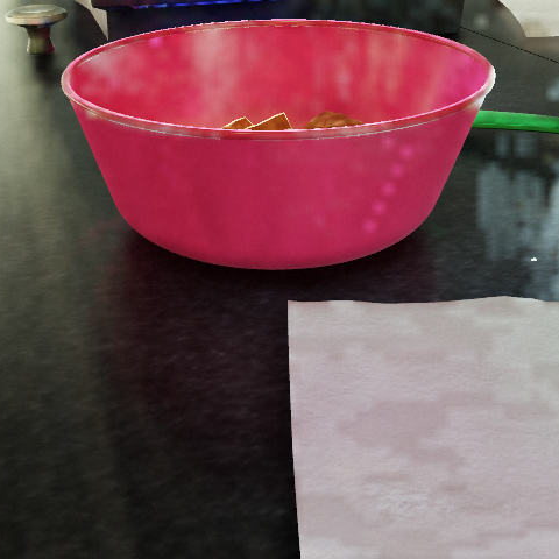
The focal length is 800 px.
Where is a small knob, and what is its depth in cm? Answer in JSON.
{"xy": [30, 15], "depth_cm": 41.6}
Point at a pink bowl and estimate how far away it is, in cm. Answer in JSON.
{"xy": [359, 169], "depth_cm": 18.5}
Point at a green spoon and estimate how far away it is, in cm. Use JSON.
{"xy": [512, 122], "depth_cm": 29.0}
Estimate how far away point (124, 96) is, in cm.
25.9
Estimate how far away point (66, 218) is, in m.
0.25
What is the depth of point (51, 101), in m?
0.36
